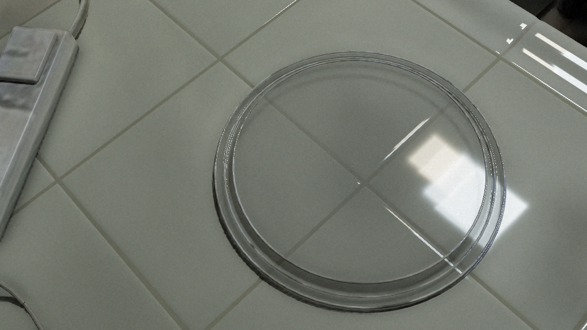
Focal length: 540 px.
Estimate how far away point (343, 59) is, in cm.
41.8
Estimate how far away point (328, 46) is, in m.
0.433
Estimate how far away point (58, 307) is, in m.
0.346
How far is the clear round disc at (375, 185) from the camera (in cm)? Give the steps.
True span ~ 20.0 cm
Edges: (217, 146), (502, 217)
Span in pixels = sqrt((502 - 217)**2 + (217 - 146)**2) = 294 px
Depth = focal length * true span / span in pixels = 540 * 20.0 / 294 = 36.7 cm
